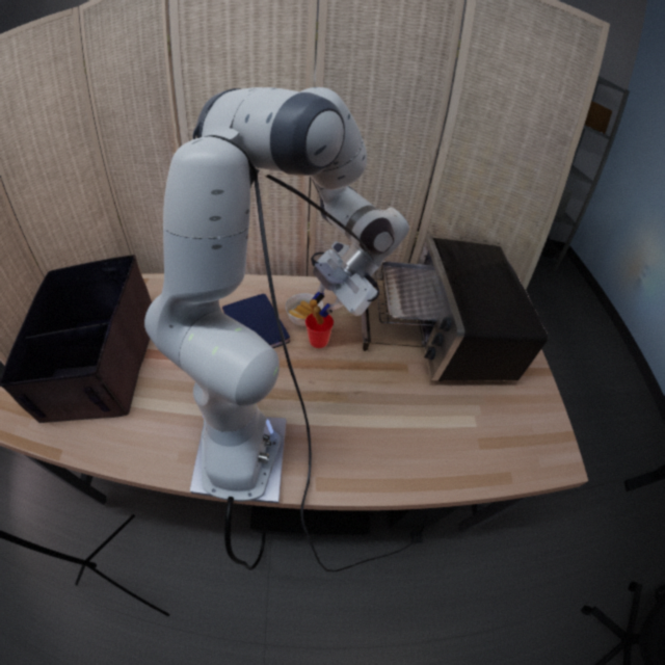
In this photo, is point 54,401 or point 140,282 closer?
point 54,401

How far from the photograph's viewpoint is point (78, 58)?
2.123 ft

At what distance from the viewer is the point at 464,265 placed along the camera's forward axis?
3.011ft

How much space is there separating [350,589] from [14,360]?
4.670 feet

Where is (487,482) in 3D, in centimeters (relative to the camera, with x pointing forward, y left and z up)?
(71.7, -37.2, -36.0)

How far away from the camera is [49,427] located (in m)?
0.718

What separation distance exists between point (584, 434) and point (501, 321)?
1.528 meters

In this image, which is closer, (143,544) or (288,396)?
(288,396)

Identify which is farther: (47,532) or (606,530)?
(606,530)

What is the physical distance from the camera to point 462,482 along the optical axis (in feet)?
2.360

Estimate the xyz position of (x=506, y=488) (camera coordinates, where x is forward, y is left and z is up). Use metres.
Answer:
(0.704, -0.421, -0.378)

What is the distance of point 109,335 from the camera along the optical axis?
710 mm

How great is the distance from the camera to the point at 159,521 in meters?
1.252

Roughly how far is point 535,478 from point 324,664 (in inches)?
42.62

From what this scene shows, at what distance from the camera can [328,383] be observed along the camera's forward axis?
895mm

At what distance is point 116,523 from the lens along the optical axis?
3.953 ft

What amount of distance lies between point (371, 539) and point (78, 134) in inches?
76.30
